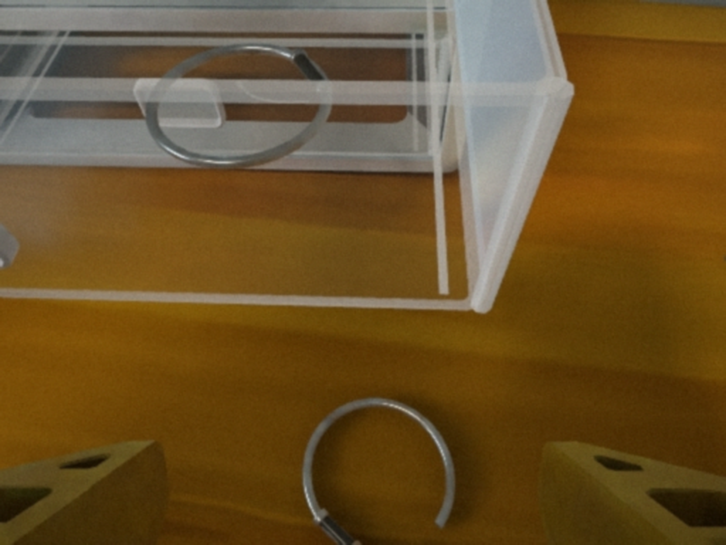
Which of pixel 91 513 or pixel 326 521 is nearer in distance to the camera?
pixel 91 513

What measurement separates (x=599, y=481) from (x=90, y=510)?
0.067m

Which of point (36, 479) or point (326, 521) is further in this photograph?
point (326, 521)

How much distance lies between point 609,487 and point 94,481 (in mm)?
68

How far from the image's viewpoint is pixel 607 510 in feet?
0.220

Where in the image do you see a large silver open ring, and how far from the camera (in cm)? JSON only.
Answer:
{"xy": [448, 500], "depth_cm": 15.9}

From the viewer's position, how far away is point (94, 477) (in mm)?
71

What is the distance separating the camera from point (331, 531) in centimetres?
15.4

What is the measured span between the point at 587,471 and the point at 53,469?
0.249 feet

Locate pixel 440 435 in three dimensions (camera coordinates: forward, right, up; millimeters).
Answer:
(170, 25, -53)

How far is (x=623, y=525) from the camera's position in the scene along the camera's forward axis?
63mm

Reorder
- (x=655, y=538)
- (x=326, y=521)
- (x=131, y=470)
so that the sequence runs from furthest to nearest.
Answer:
(x=326, y=521)
(x=131, y=470)
(x=655, y=538)

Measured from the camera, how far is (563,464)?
8.1cm

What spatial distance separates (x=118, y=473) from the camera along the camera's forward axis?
7.5cm

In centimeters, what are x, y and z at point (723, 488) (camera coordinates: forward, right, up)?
(6.7, 4.7, -2.8)

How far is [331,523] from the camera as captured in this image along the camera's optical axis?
156 mm

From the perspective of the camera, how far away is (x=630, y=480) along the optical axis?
70mm
